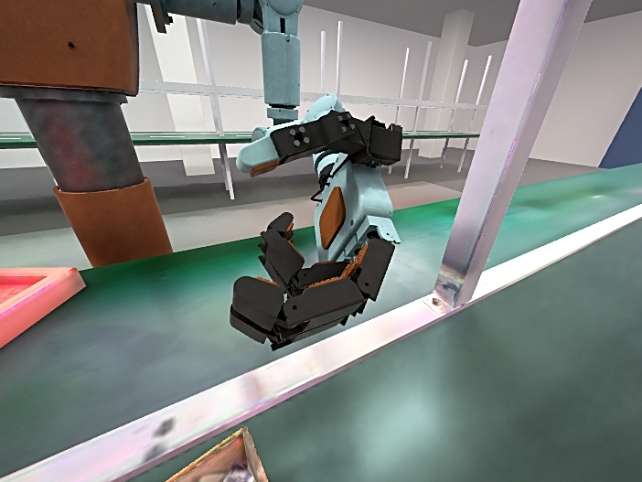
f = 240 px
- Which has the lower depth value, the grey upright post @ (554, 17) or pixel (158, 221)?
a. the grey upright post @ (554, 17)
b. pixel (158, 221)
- a
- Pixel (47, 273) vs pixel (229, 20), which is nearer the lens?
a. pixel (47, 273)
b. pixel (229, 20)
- a
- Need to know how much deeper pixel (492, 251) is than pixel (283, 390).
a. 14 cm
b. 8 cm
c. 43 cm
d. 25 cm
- d
